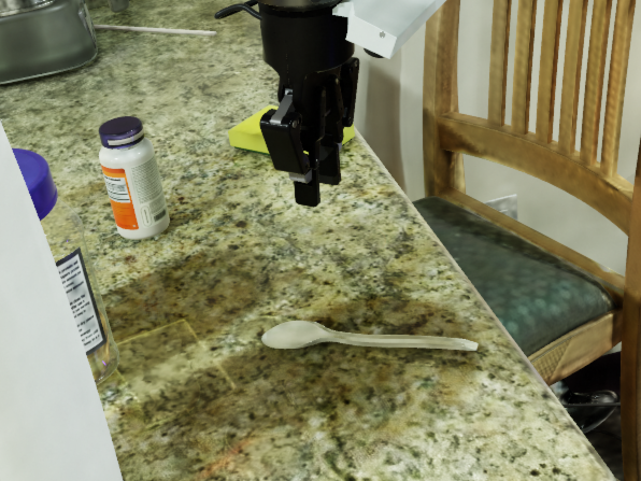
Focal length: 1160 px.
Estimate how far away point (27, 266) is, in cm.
63.7
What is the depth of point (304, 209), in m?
1.082
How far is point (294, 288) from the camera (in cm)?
97.2
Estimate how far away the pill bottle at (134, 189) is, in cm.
111.0
